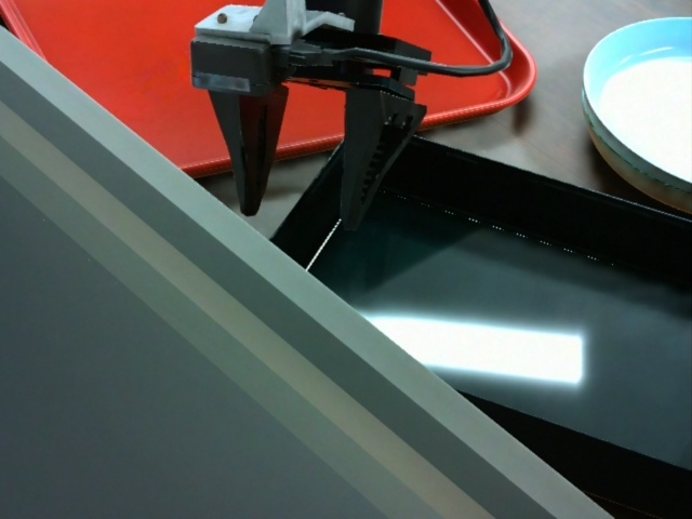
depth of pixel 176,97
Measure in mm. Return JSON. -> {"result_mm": 1076}
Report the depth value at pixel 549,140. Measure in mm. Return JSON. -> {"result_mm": 1080}
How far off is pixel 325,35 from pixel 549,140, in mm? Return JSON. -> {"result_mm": 227}
